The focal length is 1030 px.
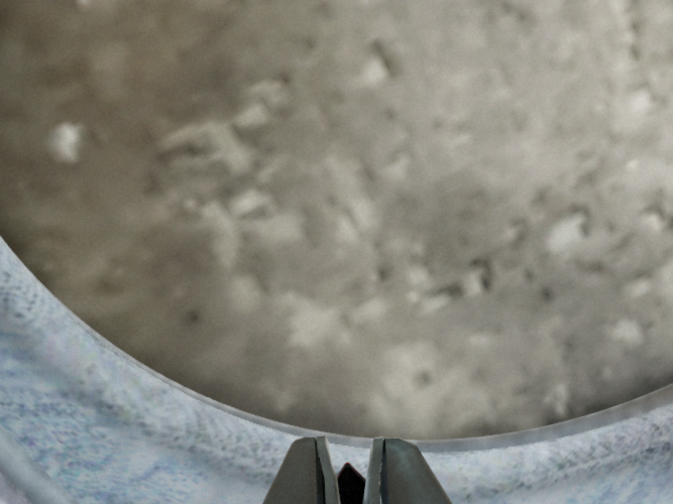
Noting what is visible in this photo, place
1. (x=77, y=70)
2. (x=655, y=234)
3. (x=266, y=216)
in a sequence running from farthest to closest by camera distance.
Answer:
(x=655, y=234) > (x=266, y=216) > (x=77, y=70)

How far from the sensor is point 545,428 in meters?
0.337

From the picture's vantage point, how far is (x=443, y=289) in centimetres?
34.4

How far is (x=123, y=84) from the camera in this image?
12.18 inches

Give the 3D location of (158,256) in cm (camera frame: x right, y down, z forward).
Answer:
(-5.6, 0.1, 32.6)

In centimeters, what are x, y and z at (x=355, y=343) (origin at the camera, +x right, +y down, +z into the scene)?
(0.6, 3.1, 34.5)

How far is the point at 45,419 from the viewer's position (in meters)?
0.302

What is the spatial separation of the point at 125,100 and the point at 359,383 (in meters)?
0.122

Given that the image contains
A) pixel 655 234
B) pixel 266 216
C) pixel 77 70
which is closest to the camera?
pixel 77 70

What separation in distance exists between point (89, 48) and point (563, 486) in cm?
20.4

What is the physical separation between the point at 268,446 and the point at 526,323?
0.104 m

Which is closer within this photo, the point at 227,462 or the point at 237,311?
the point at 227,462

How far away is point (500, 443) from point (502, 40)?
12.8 centimetres

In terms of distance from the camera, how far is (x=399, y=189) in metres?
0.332

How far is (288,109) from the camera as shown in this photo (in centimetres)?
31.9

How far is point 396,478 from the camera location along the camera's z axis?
0.091 metres

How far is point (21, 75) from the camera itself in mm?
304

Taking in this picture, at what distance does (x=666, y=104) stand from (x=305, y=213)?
0.124 meters

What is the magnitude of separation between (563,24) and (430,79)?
4.6cm

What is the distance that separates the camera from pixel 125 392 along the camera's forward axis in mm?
293

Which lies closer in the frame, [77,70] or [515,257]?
[77,70]

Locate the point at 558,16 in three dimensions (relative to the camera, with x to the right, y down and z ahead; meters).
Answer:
(0.070, -0.074, 0.325)
